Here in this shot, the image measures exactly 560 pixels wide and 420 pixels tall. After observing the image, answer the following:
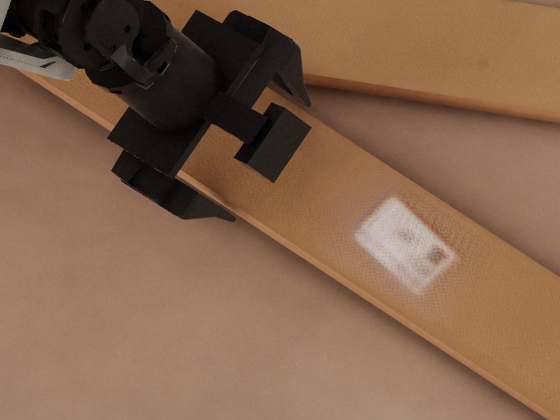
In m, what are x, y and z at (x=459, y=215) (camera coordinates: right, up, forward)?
(0.119, -0.004, 1.807)

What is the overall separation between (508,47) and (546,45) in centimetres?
2.6

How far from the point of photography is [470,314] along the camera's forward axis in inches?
70.40

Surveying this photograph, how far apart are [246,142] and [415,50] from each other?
9.05 inches

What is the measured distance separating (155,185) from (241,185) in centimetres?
8.1

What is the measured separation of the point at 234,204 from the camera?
71.12 inches

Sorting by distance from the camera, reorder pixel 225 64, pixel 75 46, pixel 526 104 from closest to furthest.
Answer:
pixel 75 46
pixel 225 64
pixel 526 104

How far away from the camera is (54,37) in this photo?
1.632m

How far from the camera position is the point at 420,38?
1.863m

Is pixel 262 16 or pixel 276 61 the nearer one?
pixel 276 61

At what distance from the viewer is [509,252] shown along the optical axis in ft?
5.909

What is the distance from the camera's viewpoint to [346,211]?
1.806 m

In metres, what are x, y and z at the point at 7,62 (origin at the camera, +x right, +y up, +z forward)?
(-0.164, 0.088, 1.633)

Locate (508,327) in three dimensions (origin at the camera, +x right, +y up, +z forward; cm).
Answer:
(15.0, -7.7, 178.6)

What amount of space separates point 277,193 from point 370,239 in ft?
0.227

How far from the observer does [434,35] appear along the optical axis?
6.117 feet

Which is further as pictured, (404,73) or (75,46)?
(404,73)

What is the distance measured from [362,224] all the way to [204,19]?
0.175 m

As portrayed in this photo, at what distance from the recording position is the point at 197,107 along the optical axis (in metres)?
1.716

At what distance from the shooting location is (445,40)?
1.863 metres

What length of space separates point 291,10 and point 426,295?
22.6 centimetres

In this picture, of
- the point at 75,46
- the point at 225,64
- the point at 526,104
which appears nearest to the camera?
the point at 75,46

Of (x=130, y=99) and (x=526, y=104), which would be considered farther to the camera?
(x=526, y=104)
